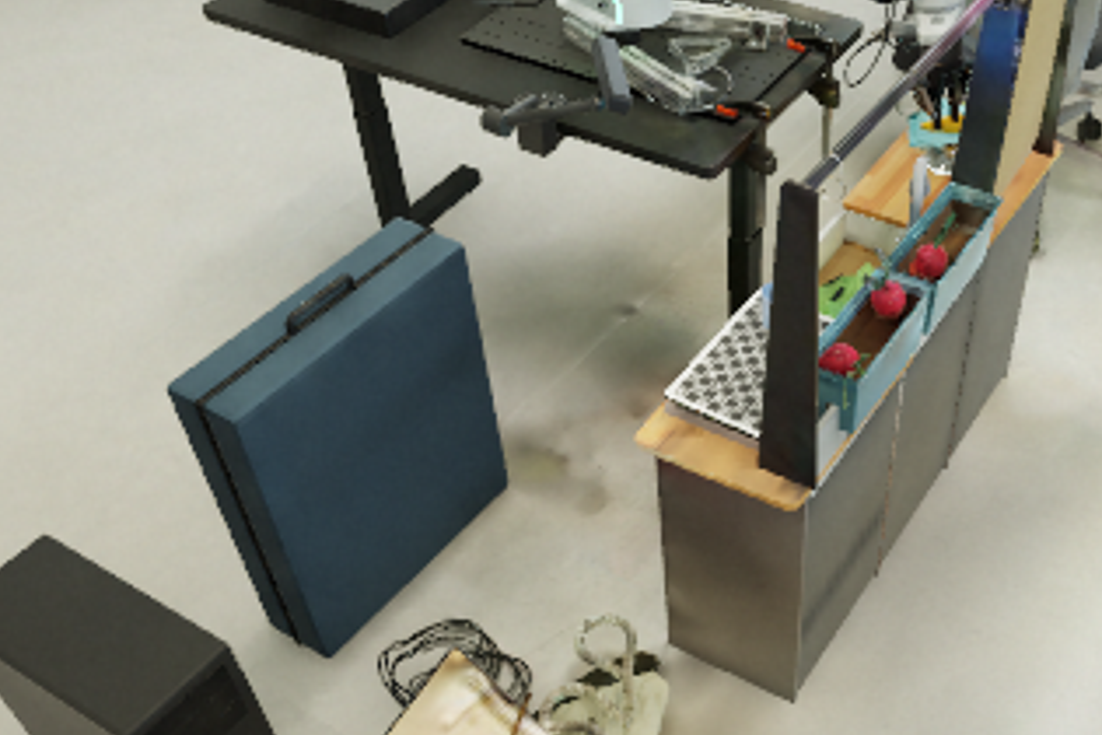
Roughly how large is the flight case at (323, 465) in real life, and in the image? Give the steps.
Actual size ≈ 55.4 cm
Edge pixels: (231, 533), (482, 350)
Size in the image = √((482 − 231)² + (533 − 350)²) = 311 px
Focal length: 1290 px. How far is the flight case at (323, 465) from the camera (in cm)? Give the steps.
Distance from the camera = focal length × actual size / size in the image = 1290 × 55.4 / 311 = 229.8 cm
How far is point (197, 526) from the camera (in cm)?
262.5
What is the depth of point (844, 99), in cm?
373.0
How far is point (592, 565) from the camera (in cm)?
256.0
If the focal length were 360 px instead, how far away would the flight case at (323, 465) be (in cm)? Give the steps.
Distance from the camera = focal length × actual size / size in the image = 360 × 55.4 / 311 = 64.1 cm
